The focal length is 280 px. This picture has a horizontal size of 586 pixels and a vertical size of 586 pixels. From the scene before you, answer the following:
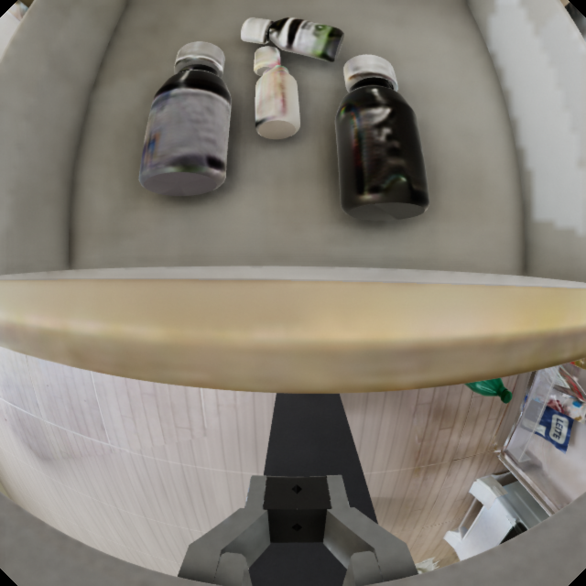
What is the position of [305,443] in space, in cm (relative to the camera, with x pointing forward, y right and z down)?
(40.0, 2.0, 24.2)

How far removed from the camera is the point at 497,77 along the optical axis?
0.134m

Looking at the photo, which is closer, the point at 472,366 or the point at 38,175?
the point at 472,366

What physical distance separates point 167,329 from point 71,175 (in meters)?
0.207

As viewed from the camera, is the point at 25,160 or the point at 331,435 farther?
the point at 331,435

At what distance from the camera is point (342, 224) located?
152 mm

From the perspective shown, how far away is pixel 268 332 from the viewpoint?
1.41 inches

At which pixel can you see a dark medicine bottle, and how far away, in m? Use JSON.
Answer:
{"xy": [393, 184], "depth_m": 0.107}

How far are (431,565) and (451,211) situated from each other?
193.9 cm

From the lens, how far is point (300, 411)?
50.7cm

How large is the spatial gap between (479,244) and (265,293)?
0.572 ft

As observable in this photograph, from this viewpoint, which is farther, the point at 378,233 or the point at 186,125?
the point at 378,233

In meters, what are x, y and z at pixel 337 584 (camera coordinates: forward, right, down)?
(0.148, 0.040, 0.264)

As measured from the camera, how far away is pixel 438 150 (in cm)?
14.5

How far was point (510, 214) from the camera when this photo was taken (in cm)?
14.8

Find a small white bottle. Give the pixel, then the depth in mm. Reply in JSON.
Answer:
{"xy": [276, 99], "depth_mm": 123}

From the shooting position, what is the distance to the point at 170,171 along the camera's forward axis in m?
0.109

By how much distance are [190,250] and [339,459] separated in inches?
13.56

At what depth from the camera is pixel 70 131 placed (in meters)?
0.134
